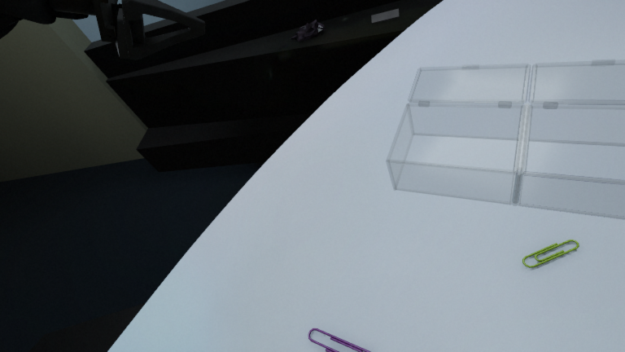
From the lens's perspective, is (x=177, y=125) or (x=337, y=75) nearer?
(x=337, y=75)

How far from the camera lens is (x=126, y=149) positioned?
5.879 feet

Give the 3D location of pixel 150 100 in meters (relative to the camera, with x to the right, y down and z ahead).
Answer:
(-0.682, -0.316, 1.517)

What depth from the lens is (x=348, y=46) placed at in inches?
42.94

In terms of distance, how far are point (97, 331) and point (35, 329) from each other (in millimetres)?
633

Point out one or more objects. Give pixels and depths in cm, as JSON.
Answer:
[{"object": "purple clip", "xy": [341, 341], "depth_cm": 21.5}, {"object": "grey flat rectangle", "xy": [381, 19], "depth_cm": 107.5}, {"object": "green clip", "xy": [552, 247], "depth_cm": 21.0}]

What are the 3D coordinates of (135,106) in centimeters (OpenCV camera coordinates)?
(-77.0, -30.3, 157.2)

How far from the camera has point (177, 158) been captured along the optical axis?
5.239 ft

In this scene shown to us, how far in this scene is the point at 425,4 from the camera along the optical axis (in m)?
1.055

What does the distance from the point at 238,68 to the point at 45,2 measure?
933 millimetres

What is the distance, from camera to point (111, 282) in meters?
1.365

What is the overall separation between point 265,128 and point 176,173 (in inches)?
21.71

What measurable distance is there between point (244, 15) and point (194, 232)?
80.9 centimetres

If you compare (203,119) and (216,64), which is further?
(203,119)

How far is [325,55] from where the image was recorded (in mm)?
1136

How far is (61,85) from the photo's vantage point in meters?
1.509

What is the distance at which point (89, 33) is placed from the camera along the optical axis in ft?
4.721

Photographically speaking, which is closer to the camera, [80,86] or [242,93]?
[242,93]
